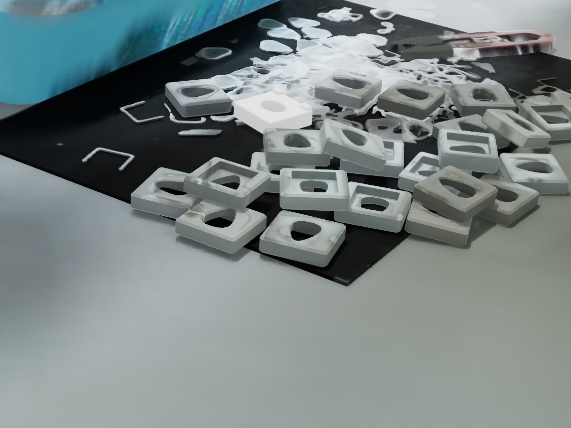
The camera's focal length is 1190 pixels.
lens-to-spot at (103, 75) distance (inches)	25.4
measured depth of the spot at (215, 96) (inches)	24.1
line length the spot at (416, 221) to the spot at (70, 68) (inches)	8.2
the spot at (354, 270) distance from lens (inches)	19.1
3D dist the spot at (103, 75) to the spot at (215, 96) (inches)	2.9
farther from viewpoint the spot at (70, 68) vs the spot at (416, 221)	spot at (70, 68)
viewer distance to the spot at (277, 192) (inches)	21.2
